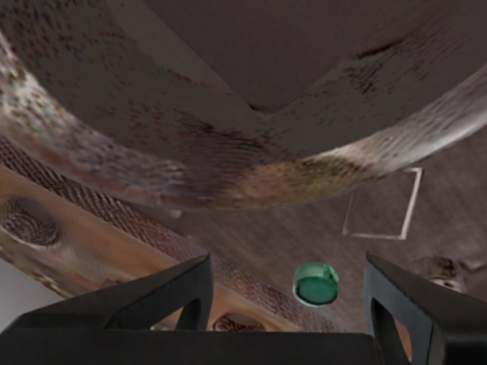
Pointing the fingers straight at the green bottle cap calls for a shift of 1 cm to the right and 6 cm down.
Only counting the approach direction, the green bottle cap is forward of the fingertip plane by 8 cm.
